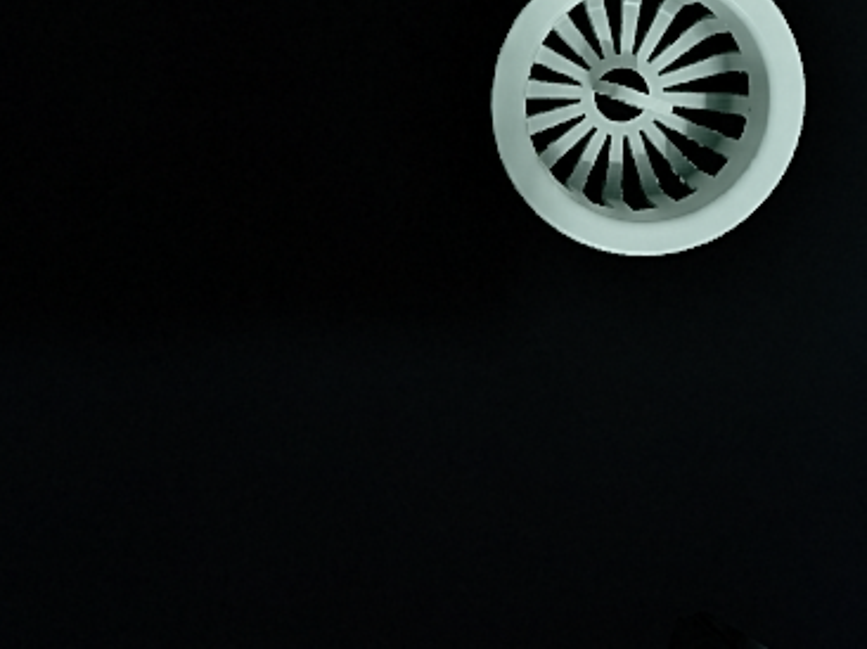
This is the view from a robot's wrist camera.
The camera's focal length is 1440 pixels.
Question: Where does the surface at column 550, row 439 sit laterally compared with the fingertips?
Answer: Right 4.4 centimetres

Question: how far do I still have to push forward to be even with the surface at column 131, row 245
Answer: 7.9 centimetres

Question: What is the forward (approach-axis) distance from the jaw tips to the surface at column 550, row 439?
Answer: 6.4 centimetres

Question: Should the hand be moved left or right to match up with the surface at column 131, row 245?
Answer: Left

